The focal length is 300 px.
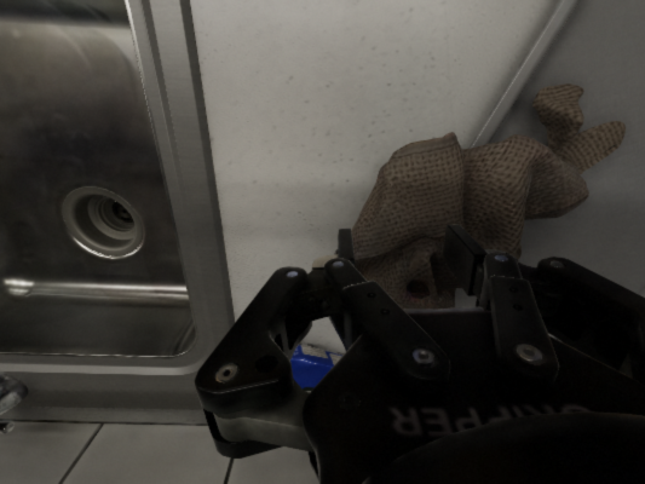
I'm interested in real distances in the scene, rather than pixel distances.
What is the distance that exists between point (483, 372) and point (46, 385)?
55.9 cm

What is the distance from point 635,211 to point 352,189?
0.944 ft

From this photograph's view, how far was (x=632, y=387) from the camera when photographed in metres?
0.07

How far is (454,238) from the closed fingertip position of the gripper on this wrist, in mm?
32

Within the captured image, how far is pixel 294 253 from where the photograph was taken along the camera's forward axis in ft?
1.05

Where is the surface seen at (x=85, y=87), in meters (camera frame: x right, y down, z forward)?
(-0.284, -0.186, 0.373)

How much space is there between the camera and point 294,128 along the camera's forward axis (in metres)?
0.27

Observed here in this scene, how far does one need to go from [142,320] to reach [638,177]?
625 mm

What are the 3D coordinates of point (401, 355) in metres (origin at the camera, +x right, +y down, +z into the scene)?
(0.019, 0.028, 0.072)

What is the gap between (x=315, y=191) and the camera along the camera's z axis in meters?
0.29

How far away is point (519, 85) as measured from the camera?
22.5cm

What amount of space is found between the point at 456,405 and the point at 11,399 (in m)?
0.57

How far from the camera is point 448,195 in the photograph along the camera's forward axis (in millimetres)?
211

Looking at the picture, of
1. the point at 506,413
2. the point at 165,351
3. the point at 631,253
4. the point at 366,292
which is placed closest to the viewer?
the point at 506,413

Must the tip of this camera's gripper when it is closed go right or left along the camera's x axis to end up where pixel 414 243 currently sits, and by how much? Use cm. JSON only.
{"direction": "right", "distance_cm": 2.9}

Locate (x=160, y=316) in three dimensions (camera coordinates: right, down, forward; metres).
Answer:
(-0.243, 0.113, 0.462)

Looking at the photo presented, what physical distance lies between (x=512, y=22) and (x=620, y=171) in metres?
0.17

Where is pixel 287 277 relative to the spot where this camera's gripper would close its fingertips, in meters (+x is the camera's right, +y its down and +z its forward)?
(-0.056, 0.014, -0.054)

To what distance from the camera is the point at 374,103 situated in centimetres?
25.3

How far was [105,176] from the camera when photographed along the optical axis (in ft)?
1.39

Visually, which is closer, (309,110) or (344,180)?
(309,110)

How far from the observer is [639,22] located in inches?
8.54

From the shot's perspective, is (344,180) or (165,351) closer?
(344,180)

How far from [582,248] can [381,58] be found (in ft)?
0.94

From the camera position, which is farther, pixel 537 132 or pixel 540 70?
pixel 537 132

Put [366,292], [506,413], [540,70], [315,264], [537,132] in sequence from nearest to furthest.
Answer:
[506,413], [366,292], [315,264], [540,70], [537,132]

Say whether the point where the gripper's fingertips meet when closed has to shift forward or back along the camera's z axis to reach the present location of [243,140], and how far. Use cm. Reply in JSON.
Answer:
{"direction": "forward", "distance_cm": 10.4}
